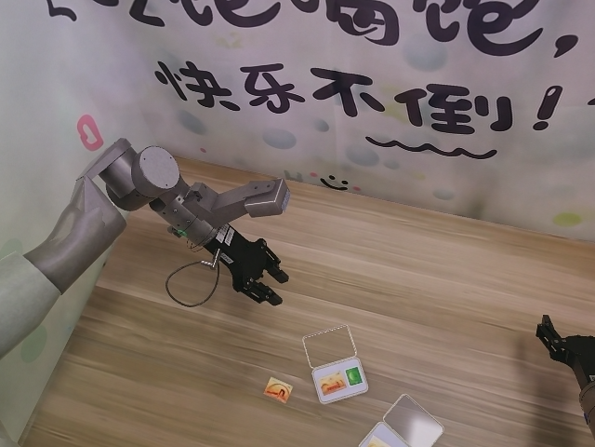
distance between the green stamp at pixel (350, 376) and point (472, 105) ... 46 centimeters
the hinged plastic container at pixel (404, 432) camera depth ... 90 centimeters
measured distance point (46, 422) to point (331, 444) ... 47 centimeters
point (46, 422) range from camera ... 95 centimeters
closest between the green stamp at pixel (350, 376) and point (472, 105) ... point (472, 105)
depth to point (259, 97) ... 91 centimeters
